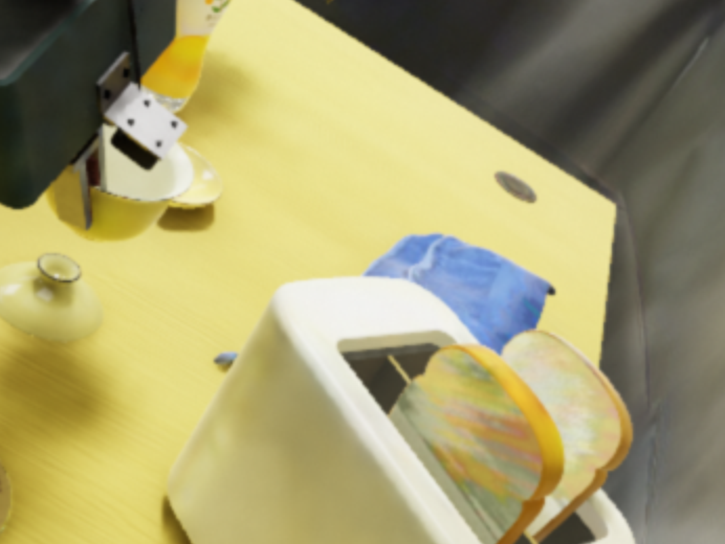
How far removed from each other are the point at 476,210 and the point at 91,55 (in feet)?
2.281

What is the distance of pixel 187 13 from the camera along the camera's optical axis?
875mm

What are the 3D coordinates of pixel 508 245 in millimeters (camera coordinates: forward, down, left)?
(1074, -28, -159)

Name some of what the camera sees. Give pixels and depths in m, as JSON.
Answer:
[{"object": "teacup lid", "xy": [24, 287], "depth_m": 0.642}]

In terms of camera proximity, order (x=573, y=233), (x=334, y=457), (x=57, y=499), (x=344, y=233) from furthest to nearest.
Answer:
(x=573, y=233) > (x=344, y=233) > (x=57, y=499) > (x=334, y=457)

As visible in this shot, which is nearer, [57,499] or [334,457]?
[334,457]

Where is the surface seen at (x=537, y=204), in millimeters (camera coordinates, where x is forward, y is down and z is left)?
(1208, -82, -215)

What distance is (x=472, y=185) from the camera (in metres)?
1.157

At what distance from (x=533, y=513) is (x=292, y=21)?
96.8 centimetres

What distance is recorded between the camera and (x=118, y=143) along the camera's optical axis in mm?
499

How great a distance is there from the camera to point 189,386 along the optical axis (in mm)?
662

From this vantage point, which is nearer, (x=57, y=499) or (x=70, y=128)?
(x=70, y=128)

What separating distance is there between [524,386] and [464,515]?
68 millimetres

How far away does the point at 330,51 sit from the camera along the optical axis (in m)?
1.269

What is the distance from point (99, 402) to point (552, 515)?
294 mm

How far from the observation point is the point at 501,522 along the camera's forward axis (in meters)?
0.430

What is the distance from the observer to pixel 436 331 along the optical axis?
1.780 ft

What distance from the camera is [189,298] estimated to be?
0.738 m
